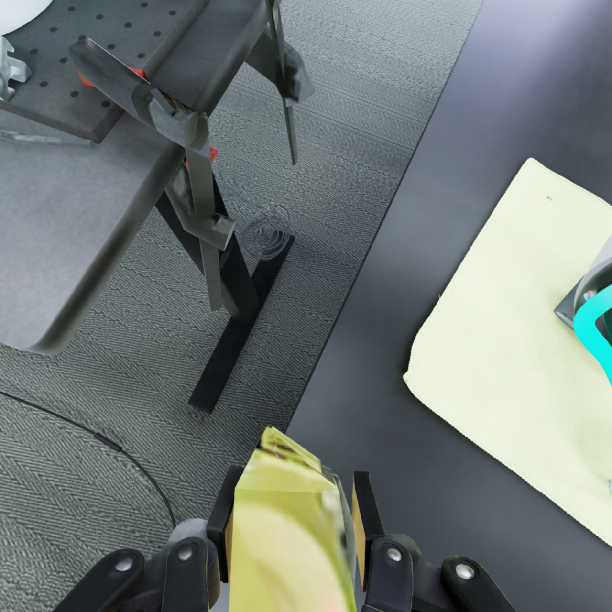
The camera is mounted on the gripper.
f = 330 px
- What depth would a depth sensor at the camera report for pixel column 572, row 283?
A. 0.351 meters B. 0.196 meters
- A. 0.351 meters
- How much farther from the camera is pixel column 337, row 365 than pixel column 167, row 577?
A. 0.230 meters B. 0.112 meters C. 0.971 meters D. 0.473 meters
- A. 0.230 meters
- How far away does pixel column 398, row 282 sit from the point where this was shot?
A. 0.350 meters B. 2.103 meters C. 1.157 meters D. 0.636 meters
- A. 0.350 meters
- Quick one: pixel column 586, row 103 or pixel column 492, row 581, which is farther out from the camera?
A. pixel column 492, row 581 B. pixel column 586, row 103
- B. pixel column 586, row 103
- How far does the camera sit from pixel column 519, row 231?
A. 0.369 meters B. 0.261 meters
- A. 0.369 meters
